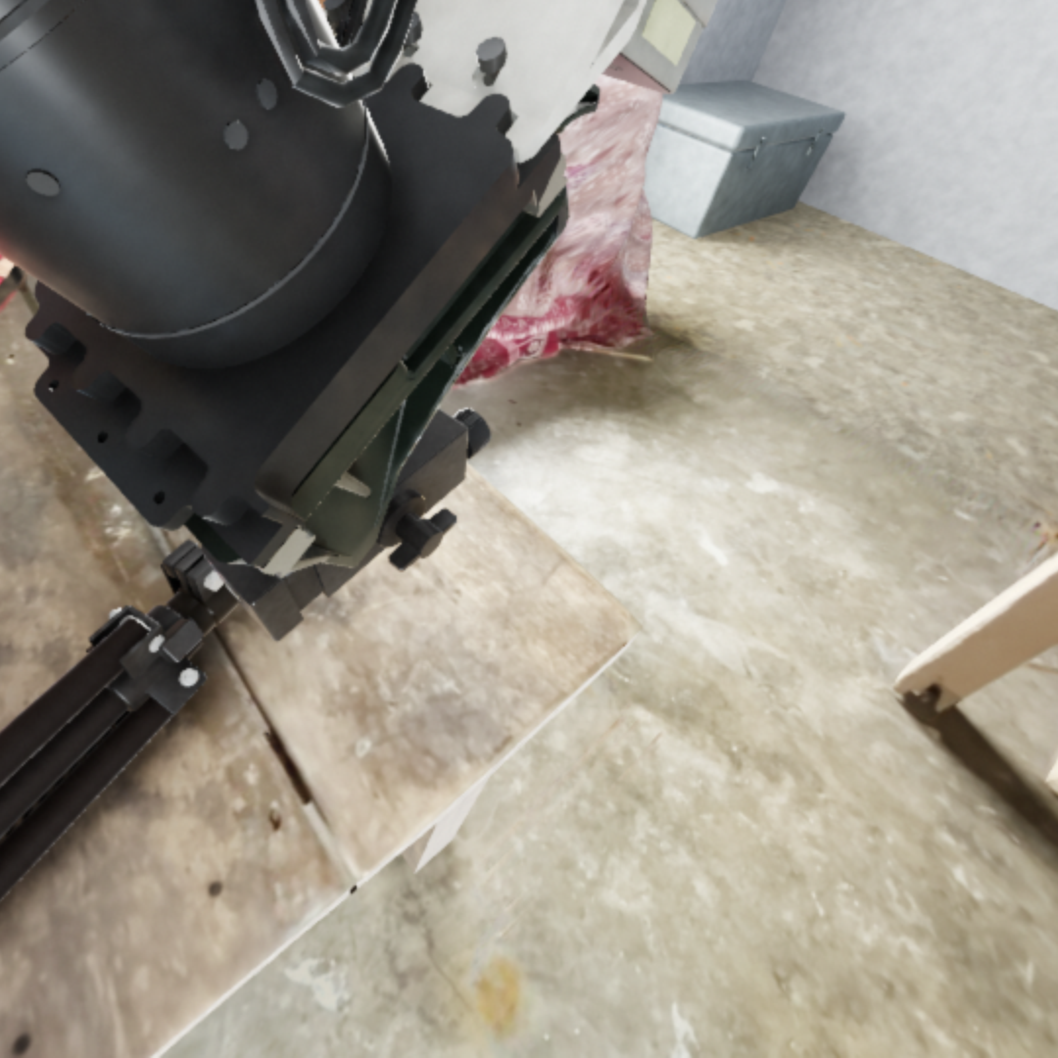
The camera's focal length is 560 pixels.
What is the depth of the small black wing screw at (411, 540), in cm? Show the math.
Actual size ≈ 2.8 cm
Endpoints: (390, 563), (445, 507)
Size in pixels = √((445 - 390)² + (563 - 507)²) = 78 px
Depth = focal length · actual size / size in pixels = 560 · 2.8 / 78 = 20.1 cm
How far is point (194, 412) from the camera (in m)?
0.091
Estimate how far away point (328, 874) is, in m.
0.232
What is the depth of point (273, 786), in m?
0.252
